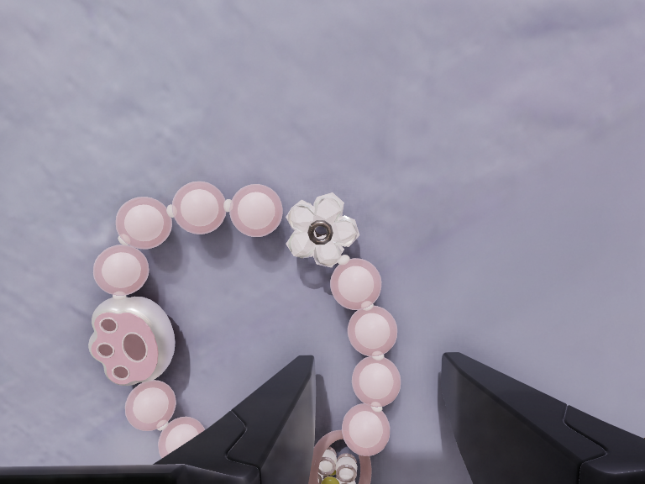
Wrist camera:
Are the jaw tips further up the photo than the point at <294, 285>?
no
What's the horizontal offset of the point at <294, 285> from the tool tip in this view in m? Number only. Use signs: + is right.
-0.022
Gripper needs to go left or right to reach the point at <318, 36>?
left
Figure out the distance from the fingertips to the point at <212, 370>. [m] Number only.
0.046
